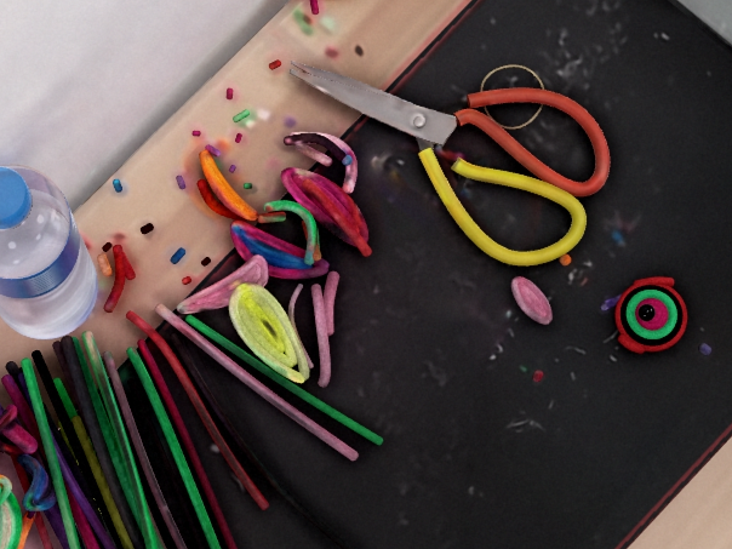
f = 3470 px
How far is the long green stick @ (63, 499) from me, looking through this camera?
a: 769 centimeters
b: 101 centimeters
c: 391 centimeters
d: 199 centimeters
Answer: d
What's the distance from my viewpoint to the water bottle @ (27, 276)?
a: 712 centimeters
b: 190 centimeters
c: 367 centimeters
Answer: b
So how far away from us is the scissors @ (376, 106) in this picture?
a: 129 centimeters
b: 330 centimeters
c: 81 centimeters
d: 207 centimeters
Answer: d
